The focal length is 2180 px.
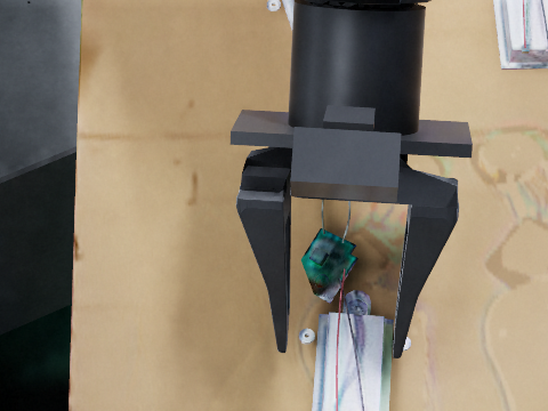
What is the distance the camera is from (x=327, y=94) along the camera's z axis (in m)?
0.92

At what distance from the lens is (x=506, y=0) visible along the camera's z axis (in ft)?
3.58

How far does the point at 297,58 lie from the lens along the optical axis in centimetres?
93.3

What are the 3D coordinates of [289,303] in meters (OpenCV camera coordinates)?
(0.007, 0.044, 0.973)

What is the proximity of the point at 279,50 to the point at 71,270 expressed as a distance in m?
0.54

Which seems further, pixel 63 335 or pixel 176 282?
pixel 63 335

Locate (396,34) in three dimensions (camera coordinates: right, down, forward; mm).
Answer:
(52, -72, 919)

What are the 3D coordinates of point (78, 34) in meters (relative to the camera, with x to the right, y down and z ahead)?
(-0.137, -0.120, 1.530)

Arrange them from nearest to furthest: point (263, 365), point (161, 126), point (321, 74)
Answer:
point (321, 74), point (263, 365), point (161, 126)

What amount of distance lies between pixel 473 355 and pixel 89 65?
0.25 metres

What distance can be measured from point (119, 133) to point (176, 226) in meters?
0.06

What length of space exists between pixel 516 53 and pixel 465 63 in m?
0.03

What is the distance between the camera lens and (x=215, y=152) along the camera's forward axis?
1.05m

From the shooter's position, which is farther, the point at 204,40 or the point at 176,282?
the point at 204,40

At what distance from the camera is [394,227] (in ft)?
3.38

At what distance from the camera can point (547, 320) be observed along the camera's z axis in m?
1.00

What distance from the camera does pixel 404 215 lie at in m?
1.03

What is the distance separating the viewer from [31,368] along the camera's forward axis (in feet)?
5.51

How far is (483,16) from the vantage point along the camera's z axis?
1.10 meters

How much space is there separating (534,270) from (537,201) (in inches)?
1.51

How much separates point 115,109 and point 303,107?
164 millimetres

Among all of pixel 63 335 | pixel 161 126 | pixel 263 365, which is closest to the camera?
pixel 263 365
